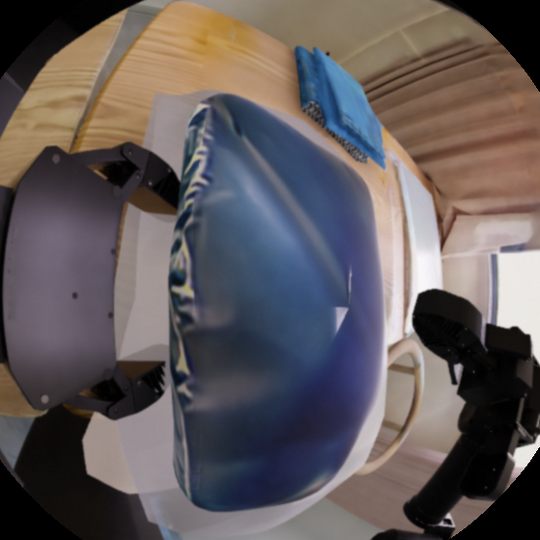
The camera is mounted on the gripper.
which one is more distant the white flat package at (424, 254) or the blue jeans at (345, 105) The white flat package.
Work out how far the wooden chair at (417, 368) is from the blue jeans at (345, 105). 85.3 cm.
Has the spot at pixel (302, 420) got more than 7 cm of space between it and the camera? (Y/N) Y.
Report the depth value at the wooden chair at (417, 368). 66.0 cm.
How far would I have to move to get from the spot at pixel (160, 378) to the white flat package at (424, 254) in a straight line? 63.8 cm.
